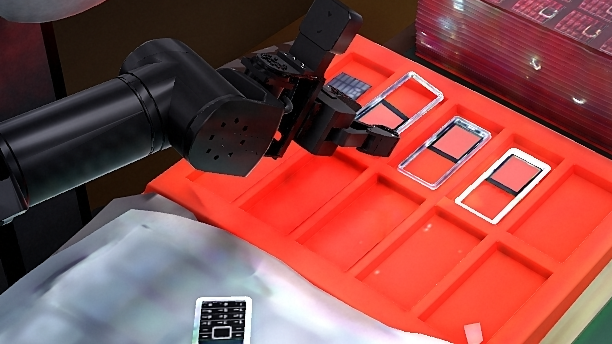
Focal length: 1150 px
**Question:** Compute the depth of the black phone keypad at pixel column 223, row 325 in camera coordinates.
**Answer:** about 1.16 m

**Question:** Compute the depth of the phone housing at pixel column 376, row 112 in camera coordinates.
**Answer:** about 1.36 m

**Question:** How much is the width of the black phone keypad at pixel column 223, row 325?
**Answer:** about 0.05 m

